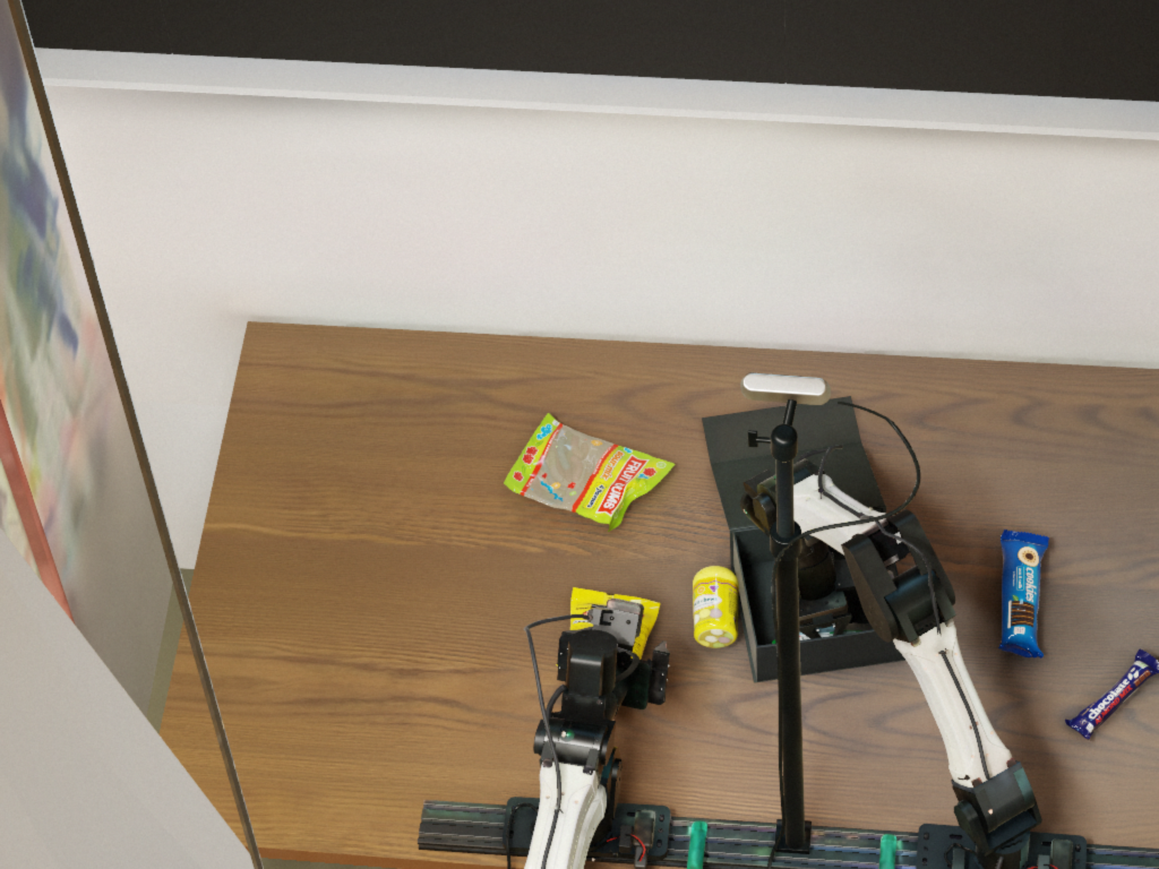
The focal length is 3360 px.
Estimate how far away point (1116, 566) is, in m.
4.279
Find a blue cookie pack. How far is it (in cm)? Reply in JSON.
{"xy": [1021, 620], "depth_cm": 419.0}
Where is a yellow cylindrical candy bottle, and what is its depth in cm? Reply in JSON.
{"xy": [715, 620], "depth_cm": 419.9}
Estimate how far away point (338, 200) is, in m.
4.480
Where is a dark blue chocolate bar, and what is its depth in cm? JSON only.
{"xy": [1096, 713], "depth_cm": 412.7}
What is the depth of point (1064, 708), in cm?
415.9
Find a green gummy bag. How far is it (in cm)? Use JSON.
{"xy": [585, 476], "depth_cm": 437.6}
